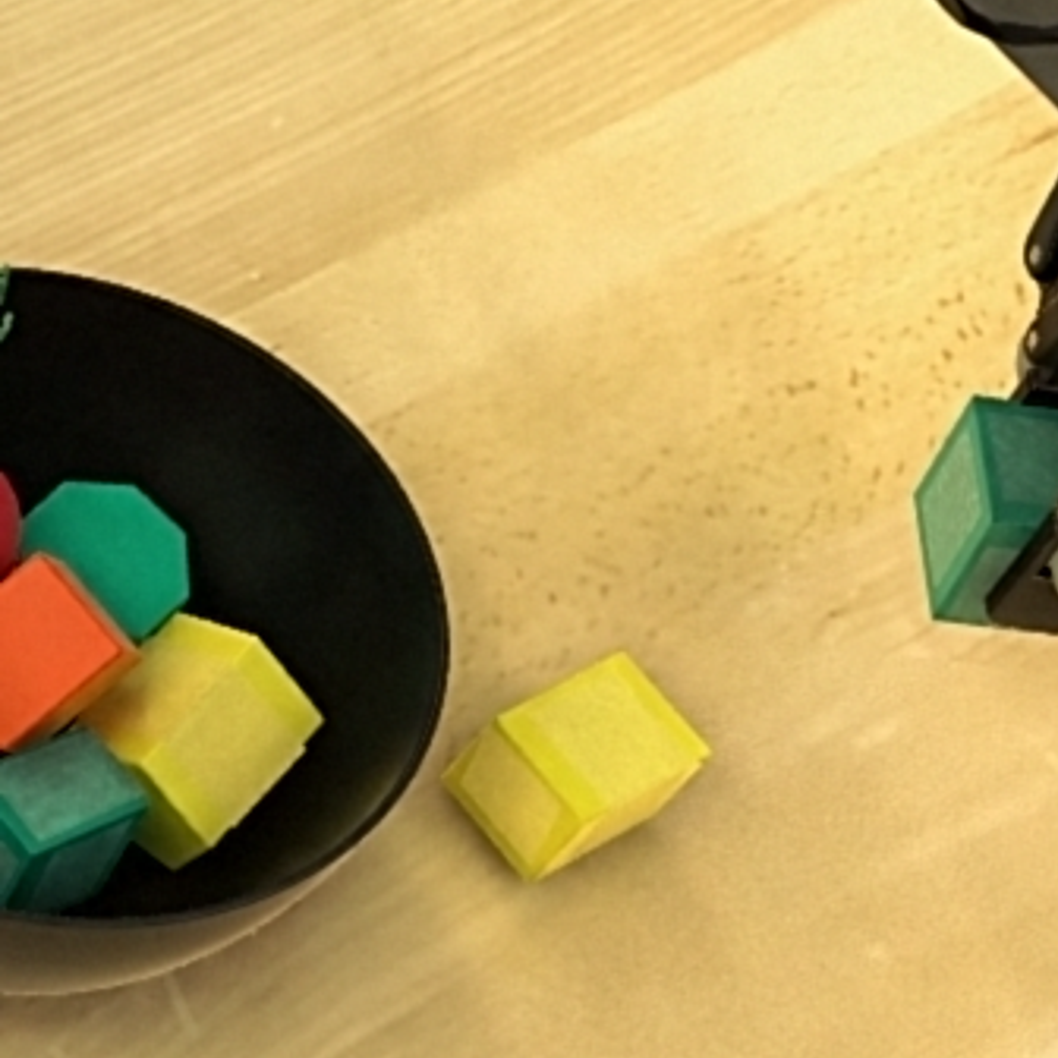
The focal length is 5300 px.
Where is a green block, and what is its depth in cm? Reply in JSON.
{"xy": [958, 536], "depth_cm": 120.8}
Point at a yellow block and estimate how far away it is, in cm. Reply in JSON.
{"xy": [221, 697], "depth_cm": 113.0}
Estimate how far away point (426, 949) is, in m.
1.168
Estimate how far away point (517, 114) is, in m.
1.341
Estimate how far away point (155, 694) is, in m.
1.132
